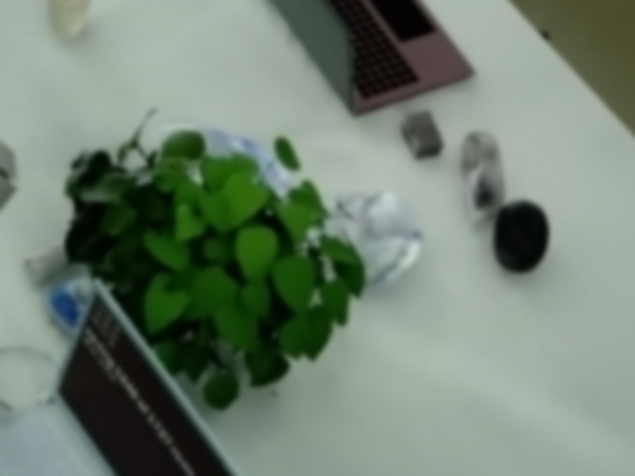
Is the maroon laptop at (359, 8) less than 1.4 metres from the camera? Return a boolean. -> False
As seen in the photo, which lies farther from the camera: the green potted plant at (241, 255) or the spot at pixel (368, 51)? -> The spot at pixel (368, 51) is the farther one.
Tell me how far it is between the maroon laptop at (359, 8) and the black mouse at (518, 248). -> Somewhere around 0.56 metres.
